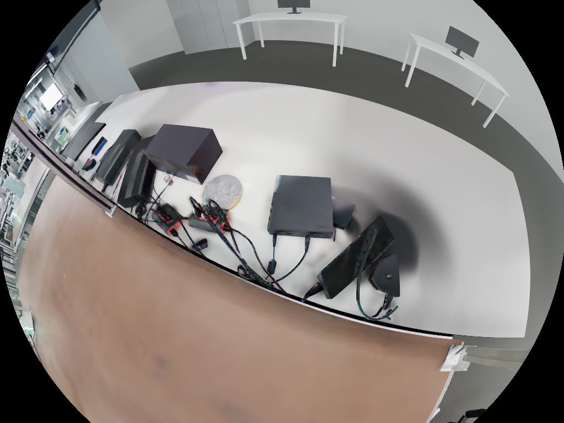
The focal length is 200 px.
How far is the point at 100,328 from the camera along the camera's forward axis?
350mm

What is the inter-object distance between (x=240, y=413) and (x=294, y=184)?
0.569 metres

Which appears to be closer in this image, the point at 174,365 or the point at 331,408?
the point at 331,408

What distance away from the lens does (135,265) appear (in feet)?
1.451

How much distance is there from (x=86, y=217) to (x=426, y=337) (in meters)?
1.222

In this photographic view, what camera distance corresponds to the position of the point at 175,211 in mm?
474

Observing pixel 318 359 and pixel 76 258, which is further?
pixel 76 258

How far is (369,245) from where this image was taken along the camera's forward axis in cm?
34.3

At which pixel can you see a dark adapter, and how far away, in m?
[384,271], 0.363 m

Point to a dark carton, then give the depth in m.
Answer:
(193, 148), 0.461 m

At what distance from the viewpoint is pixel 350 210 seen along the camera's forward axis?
1.415 ft

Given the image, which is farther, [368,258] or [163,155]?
[163,155]

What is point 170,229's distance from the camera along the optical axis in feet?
1.482

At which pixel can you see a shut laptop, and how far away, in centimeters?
[82,139], 83.7 centimeters

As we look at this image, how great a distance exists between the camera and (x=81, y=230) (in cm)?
51.6

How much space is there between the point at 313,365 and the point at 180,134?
2.241 ft

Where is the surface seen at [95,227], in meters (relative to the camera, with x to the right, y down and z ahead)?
(-0.719, 0.061, 0.513)

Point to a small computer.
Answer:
(298, 213)

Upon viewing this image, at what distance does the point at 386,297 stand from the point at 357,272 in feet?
0.340

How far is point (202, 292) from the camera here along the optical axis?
40.4cm

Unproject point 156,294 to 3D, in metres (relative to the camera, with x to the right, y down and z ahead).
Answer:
(-0.326, 0.215, 0.405)
